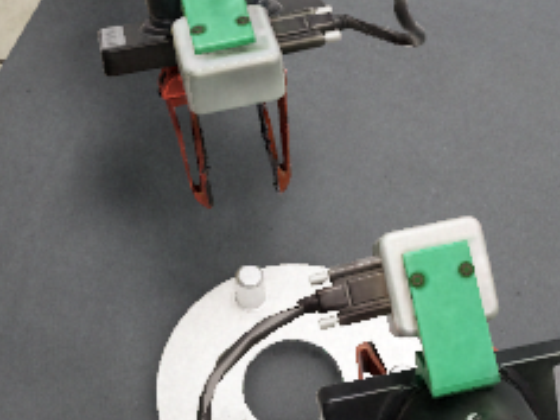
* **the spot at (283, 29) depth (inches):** 24
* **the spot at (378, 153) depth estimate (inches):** 31
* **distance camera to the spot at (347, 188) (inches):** 30
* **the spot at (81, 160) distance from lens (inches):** 31
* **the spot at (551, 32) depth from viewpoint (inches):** 32
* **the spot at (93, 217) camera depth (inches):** 30
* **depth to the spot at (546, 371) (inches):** 23
